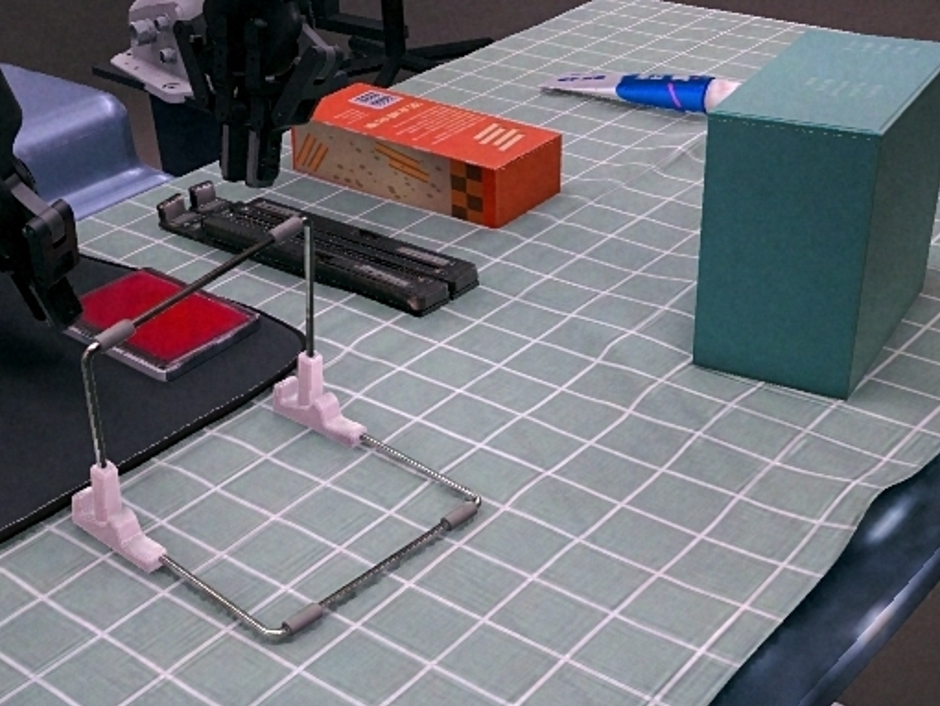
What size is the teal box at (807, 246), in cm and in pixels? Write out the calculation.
True span ≈ 21.9 cm
Opposite edges: (784, 386), (843, 33)
Span in the image = √((843 − 784)² + (386 − 33)²) = 358 px
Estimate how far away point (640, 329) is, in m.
0.861
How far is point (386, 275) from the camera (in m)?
0.910
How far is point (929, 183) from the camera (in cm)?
82.3
